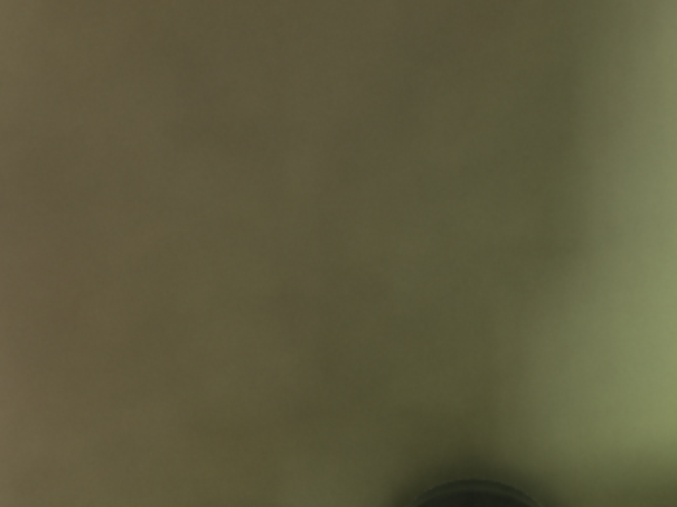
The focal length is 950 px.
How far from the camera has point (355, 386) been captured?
0.324ft

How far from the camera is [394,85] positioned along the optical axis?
3.53 inches

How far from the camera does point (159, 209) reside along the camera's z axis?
9.6 cm

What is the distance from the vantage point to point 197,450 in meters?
0.103

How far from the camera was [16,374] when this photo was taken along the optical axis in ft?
0.339

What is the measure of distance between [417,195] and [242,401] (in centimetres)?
2.9

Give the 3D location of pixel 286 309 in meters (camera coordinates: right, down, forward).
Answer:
(-0.005, 0.006, 0.097)

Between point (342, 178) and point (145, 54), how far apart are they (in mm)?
22

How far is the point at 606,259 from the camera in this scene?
91mm

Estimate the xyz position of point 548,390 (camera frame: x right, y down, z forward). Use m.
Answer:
(0.022, 0.014, 0.096)

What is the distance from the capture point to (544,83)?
88mm

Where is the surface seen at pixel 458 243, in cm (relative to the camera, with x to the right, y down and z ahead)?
(1.2, -0.1, 9.3)

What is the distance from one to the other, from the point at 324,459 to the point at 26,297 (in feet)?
0.114

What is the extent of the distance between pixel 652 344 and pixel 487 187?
0.077 feet

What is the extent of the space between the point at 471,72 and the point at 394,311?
0.082ft

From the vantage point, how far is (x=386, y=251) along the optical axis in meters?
0.094

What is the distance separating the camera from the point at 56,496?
0.351 ft
